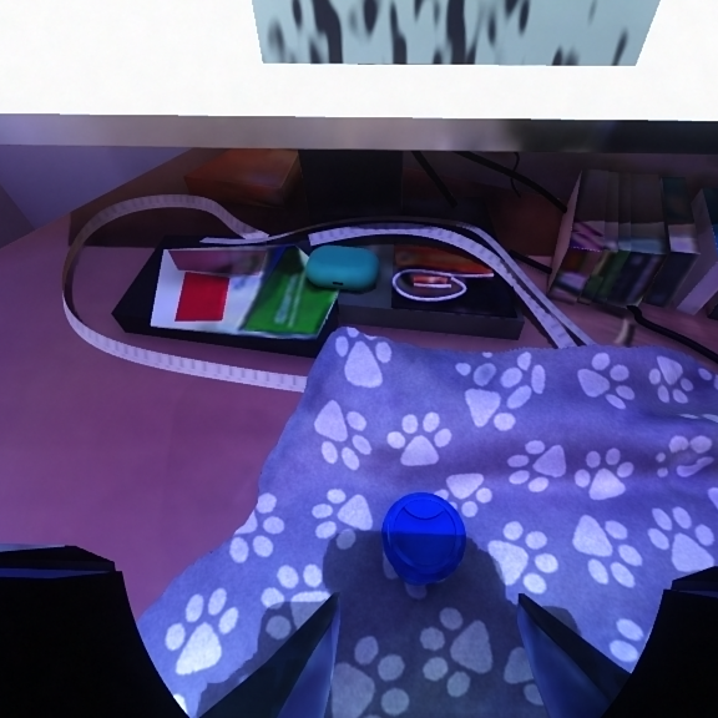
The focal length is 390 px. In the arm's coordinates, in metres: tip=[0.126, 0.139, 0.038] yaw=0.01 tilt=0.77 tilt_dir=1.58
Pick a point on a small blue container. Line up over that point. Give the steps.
Small blue container: at (425, 554)
Going straight down, the gripper lands at: (416, 631)
Gap right in the image ≈ 0.002 m
Gap up in the image ≈ 0.024 m
Image right, in the arm's axes = (cos(yaw), sin(yaw)) = (cos(0.01), sin(0.01)) = (1.000, 0.010)
Image up, in the arm's axes = (-sin(yaw), cos(yaw)) = (-0.010, 1.000)
Move = gap right × image right + gap up × image up = 0.002 × (1.000, 0.010) + 0.024 × (-0.010, 1.000) = (0.002, 0.024) m
Target = tip + move = (0.126, 0.139) + (0.002, 0.024) = (0.128, 0.163) m
Distance to move = √(0.002² + 0.024²) = 0.024 m
Lined up before moving (within 0.02 m)? 0.024 ≥ 0.02, so no
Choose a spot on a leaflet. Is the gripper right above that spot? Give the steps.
Leaflet: at (211, 294)
Going straight down, the gripper lands at: (416, 631)
Gap right in the image ≈ -0.161 m
Gap up in the image ≈ 0.227 m
Image right, in the arm's axes = (cos(yaw), sin(yaw)) = (cos(0.01), sin(0.01)) = (1.000, 0.010)
Image up, in the arm's axes = (-sin(yaw), cos(yaw)) = (-0.010, 1.000)
Move = gap right × image right + gap up × image up = -0.161 × (1.000, 0.010) + 0.227 × (-0.010, 1.000) = (-0.163, 0.225) m
Target = tip + move = (0.126, 0.139) + (-0.163, 0.225) = (-0.037, 0.364) m
Distance to move = √((-0.163)² + 0.225²) = 0.278 m
Lined up (within 0.02 m)? 0.278 ≥ 0.02, so no
